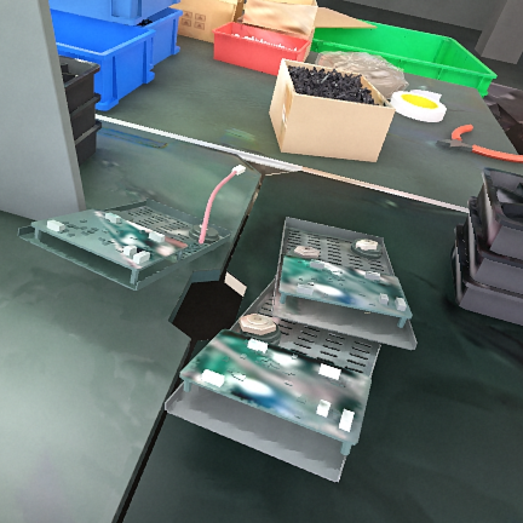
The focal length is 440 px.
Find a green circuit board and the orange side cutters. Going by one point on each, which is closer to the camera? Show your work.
Green circuit board: pixel (375, 293), depth ≈ 35.6 cm
Orange side cutters: pixel (505, 157), depth ≈ 78.1 cm
Comparison: 35.6 < 78.1
Closer: green circuit board
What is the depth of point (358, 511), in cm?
27.4
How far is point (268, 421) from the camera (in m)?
0.27
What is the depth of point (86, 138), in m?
0.52
